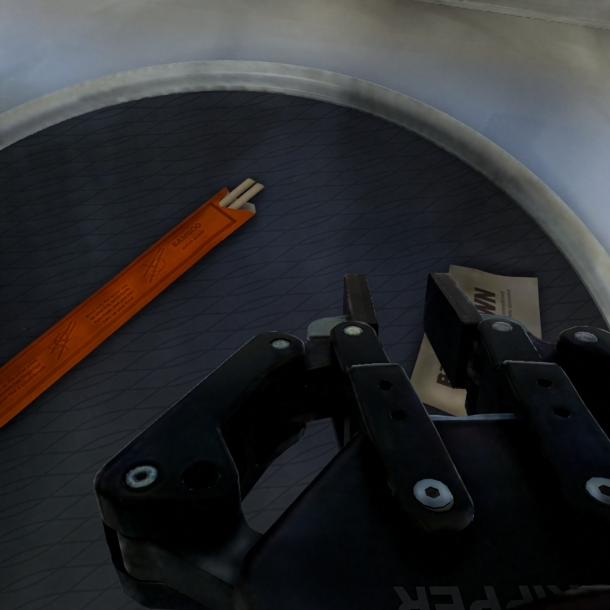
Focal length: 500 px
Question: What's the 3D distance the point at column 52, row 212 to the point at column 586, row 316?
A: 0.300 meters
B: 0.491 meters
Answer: A: 0.300 meters

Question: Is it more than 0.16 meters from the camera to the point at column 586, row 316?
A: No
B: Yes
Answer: B: Yes

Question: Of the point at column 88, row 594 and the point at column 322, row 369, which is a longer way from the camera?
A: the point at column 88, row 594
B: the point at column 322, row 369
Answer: A: the point at column 88, row 594

